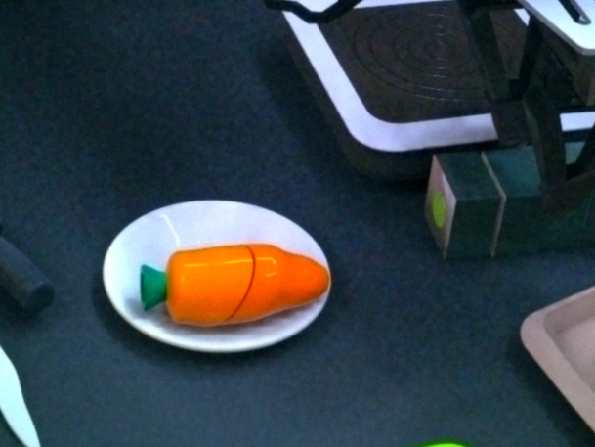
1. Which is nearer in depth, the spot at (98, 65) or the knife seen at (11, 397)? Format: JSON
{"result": "knife seen at (11, 397)"}
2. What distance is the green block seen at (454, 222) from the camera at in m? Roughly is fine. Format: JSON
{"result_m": 0.64}
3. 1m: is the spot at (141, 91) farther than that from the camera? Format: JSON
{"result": false}
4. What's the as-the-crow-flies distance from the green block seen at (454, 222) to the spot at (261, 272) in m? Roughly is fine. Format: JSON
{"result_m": 0.10}
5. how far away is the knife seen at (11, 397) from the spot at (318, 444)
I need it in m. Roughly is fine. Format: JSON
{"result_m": 0.12}
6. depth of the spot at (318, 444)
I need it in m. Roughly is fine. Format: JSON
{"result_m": 0.56}
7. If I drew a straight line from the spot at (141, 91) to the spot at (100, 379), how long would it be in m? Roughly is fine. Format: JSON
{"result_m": 0.21}
